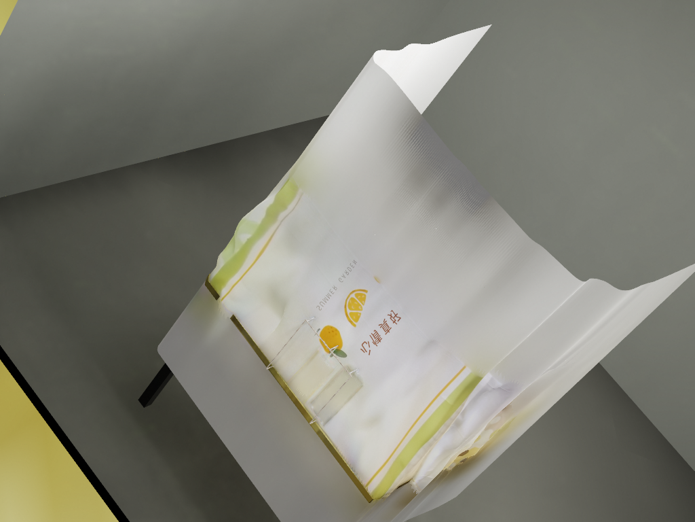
**How far is point 14,66 from where the picture was taken (m)? Return JSON.**
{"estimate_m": 4.85}

**Pick the farther one: point 3,58 or point 26,236. Return JSON.**
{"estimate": "point 26,236"}

**the depth at point 80,404 (m)? Return JSON.**
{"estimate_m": 5.07}

**Depth to point 47,138, please. (Unit: m) Return JSON.**
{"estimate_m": 5.43}

**Along the viewing direction, how far away is point 14,43 (m)? Return JSON.**
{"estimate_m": 4.73}

**Can you estimate how far point 47,138 is from point 14,66 (m)? Return JSON.**
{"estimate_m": 0.61}

